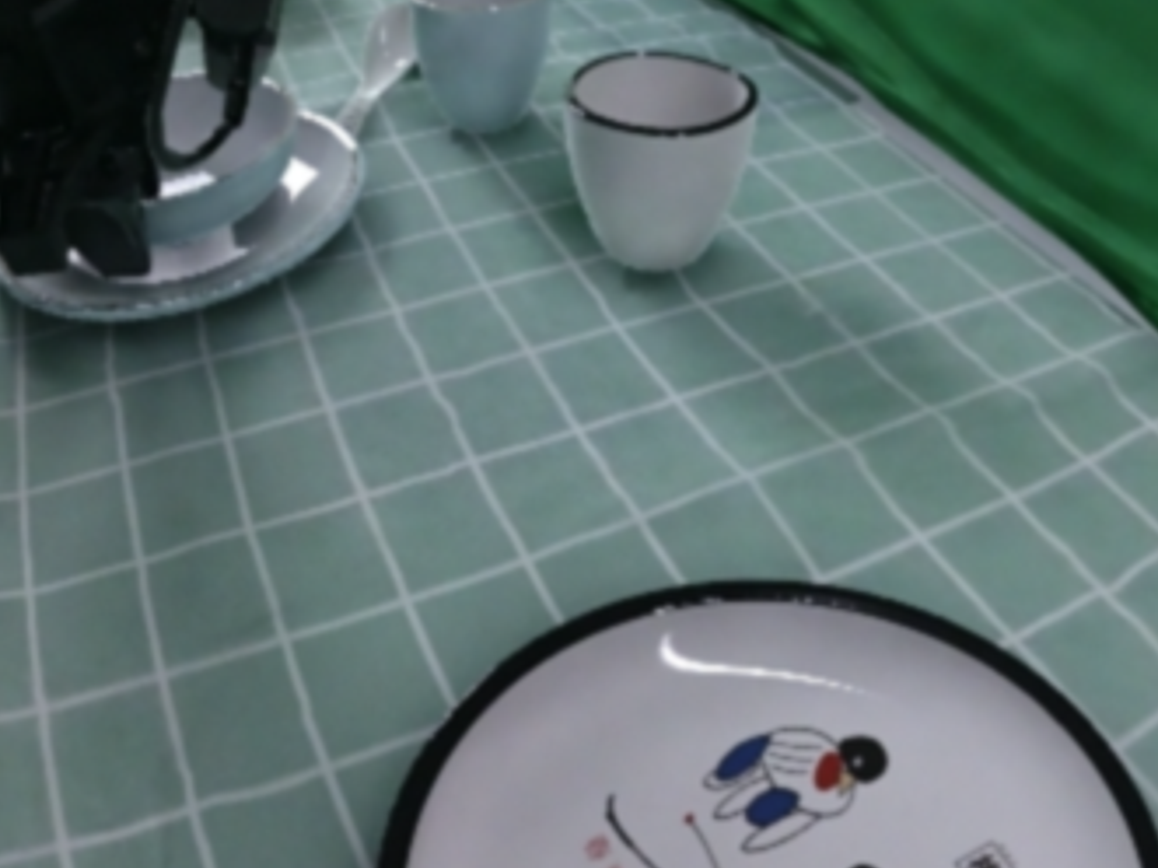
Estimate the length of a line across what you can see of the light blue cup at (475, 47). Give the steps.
True size ≈ 6.7 cm
Endpoints: (412, 47), (549, 47)
Size in pixels = 549 - 412 = 137 px
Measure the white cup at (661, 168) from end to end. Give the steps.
True size ≈ 9.2 cm
Endpoints: (661, 53), (661, 269)
Size in pixels = 269 - 53 = 216 px
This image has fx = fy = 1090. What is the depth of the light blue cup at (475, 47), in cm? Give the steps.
Depth = focal length · true size / size in pixels = 1090 · 6.7 / 137 = 53.3 cm
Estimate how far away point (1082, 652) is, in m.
0.306
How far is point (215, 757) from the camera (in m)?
0.254
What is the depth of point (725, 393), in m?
0.392
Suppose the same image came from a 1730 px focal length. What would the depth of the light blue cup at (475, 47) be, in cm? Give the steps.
Depth = focal length · true size / size in pixels = 1730 · 6.7 / 137 = 84.6 cm
